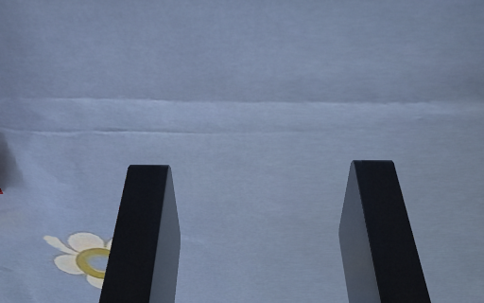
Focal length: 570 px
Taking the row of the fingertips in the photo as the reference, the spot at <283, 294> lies below it.
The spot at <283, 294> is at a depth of 30.7 centimetres.
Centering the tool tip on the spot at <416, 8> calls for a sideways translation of 5.1 centimetres right.
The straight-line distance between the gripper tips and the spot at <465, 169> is 16.6 centimetres.
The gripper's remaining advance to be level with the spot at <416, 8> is 9.2 centimetres.
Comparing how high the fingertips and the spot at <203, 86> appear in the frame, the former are lower.
